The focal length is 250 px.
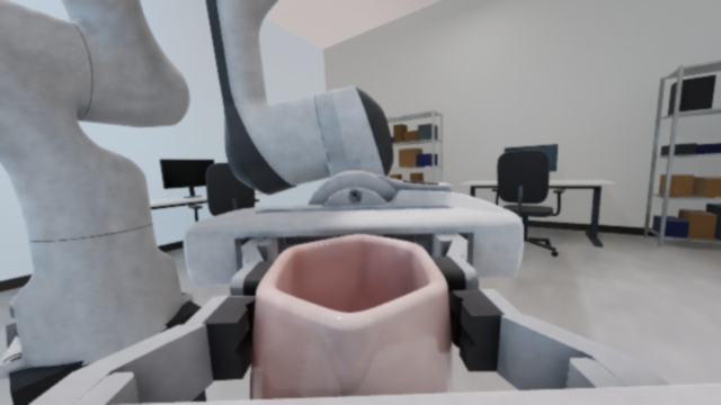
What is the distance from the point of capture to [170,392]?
6.1cm

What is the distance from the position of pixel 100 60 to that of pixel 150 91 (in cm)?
5.1

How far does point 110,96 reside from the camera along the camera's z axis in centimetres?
29.9

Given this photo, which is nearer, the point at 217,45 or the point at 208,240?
the point at 208,240

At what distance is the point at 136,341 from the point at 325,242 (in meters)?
0.36

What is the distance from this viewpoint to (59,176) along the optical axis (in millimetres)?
265

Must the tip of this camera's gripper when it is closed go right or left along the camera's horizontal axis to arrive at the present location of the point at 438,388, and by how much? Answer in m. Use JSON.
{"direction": "right", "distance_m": 0.025}

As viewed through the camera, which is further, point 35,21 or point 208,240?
point 35,21

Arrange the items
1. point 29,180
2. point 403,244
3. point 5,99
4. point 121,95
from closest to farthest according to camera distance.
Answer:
point 403,244
point 5,99
point 29,180
point 121,95

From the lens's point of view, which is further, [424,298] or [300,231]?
[300,231]

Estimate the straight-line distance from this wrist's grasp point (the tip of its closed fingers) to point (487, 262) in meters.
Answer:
0.09

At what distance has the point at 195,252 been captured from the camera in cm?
13.9

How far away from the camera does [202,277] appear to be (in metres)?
0.14

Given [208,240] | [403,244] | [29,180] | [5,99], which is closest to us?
[403,244]

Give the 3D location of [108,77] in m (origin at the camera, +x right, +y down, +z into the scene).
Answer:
(-0.293, -0.146, 0.291)

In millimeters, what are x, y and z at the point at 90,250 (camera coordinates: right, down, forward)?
(-306, 54, 283)

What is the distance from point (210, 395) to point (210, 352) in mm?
1499

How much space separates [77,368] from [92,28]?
38.1 centimetres

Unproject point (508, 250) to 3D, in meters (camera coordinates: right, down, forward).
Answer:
(0.084, 0.027, 0.142)

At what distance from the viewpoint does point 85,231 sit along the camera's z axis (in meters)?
0.28

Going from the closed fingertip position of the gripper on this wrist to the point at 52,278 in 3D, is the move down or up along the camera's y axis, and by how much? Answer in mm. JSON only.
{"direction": "down", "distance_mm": 45}

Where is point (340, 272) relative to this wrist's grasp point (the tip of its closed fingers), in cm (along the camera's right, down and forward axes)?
(-0.8, -0.4, 3.1)

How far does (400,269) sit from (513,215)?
3.26 inches

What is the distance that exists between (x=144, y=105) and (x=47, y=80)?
85 millimetres

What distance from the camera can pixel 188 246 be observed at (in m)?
0.14

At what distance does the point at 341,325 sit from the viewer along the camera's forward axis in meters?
0.06

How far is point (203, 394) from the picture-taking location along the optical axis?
0.37m
